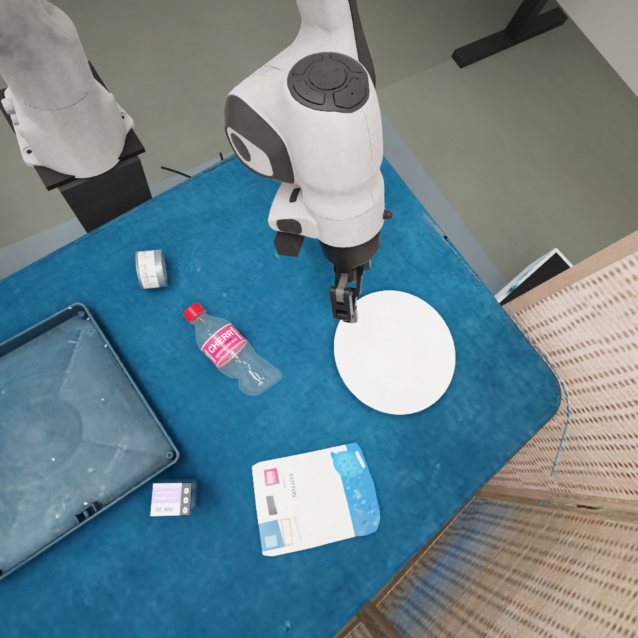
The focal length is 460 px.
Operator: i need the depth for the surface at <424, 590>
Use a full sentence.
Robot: The surface at <424, 590> appears at a camera distance of 42.7 in.
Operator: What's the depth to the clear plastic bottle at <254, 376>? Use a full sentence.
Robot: By my estimate, the clear plastic bottle at <254, 376> is 26.1 in from the camera.
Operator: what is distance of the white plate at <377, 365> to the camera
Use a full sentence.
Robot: By my estimate, the white plate at <377, 365> is 29.8 in from the camera.
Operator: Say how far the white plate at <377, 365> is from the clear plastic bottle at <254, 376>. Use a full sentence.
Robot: From the white plate at <377, 365> to the clear plastic bottle at <254, 376> it is 8.4 in.
